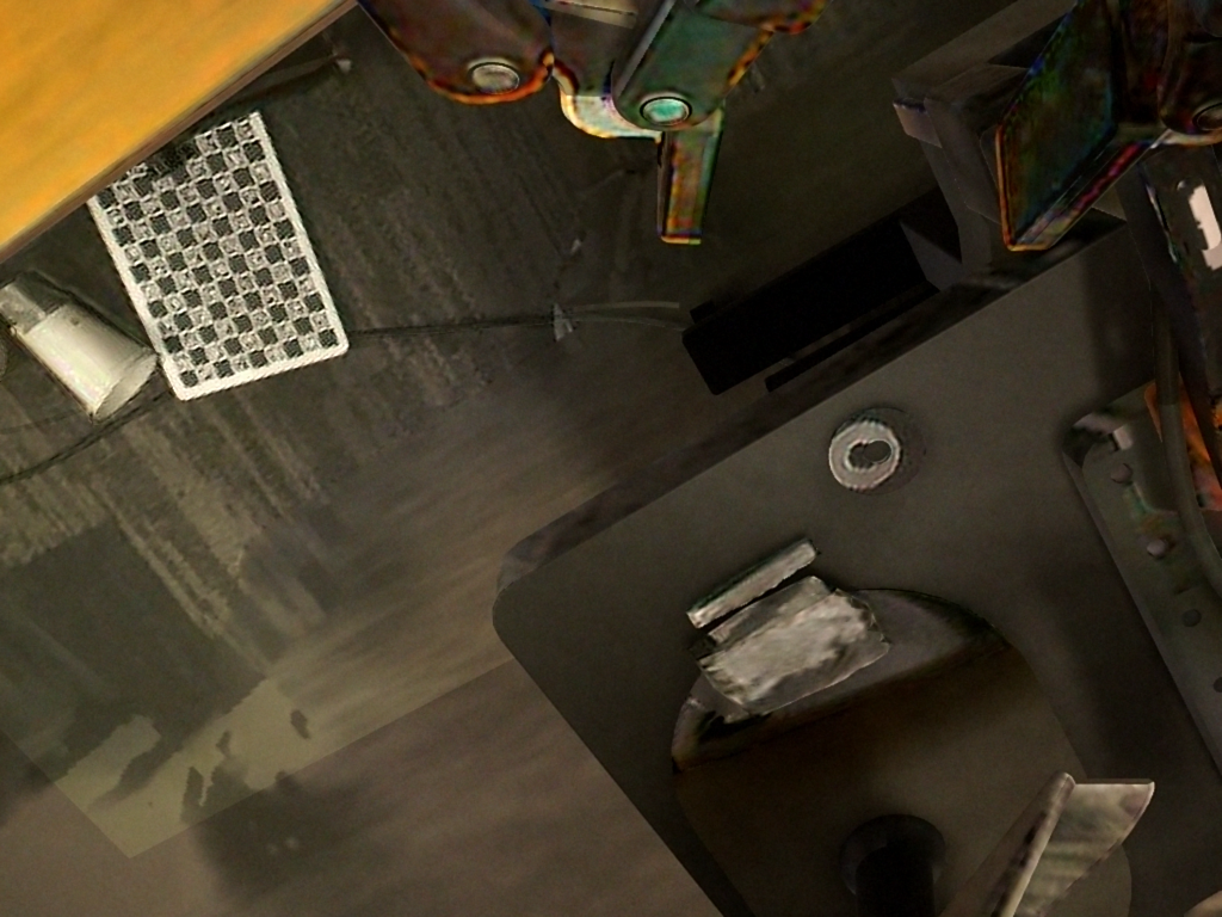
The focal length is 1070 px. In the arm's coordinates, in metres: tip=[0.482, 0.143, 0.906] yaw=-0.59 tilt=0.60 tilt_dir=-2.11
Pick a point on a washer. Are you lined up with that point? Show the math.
Washer: pixel (862, 481)
Where the gripper would land if lowered straight down: (634, 40)
Error right in the picture ≈ 0.033 m
Error up in the picture ≈ -0.089 m
Picture right, in the arm's axes = (cos(yaw), sin(yaw)) = (cos(-0.59), sin(-0.59)) = (0.831, -0.556)
Picture up, in the arm's axes = (-sin(yaw), cos(yaw)) = (0.556, 0.831)
Move = error right × picture right + error up × picture up = 0.033 × (0.831, -0.556) + (-0.089) × (0.556, 0.831) = (-0.022, -0.092) m
Goal = tip + move = (0.482, 0.143) + (-0.022, -0.092) = (0.460, 0.051) m
Length of the move = √((-0.022)² + (-0.092)²) = 0.095 m
Lined up (within 0.02 m)? 0.095 ≥ 0.02, so no
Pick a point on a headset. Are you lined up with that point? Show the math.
Headset: pixel (1082, 822)
Where the gripper would land if lowered straight down: (634, 40)
Error right in the picture ≈ 0.058 m
Error up in the picture ≈ -0.120 m
Picture right, in the arm's axes = (cos(yaw), sin(yaw)) = (cos(-0.59), sin(-0.59)) = (0.831, -0.556)
Picture up, in the arm's axes = (-sin(yaw), cos(yaw)) = (0.556, 0.831)
Move = error right × picture right + error up × picture up = 0.058 × (0.831, -0.556) + (-0.120) × (0.556, 0.831) = (-0.019, -0.132) m
Goal = tip + move = (0.482, 0.143) + (-0.019, -0.132) = (0.463, 0.011) m
Length of the move = √((-0.019)² + (-0.132)²) = 0.133 m
Lined up (within 0.02 m)? 0.133 ≥ 0.02, so no
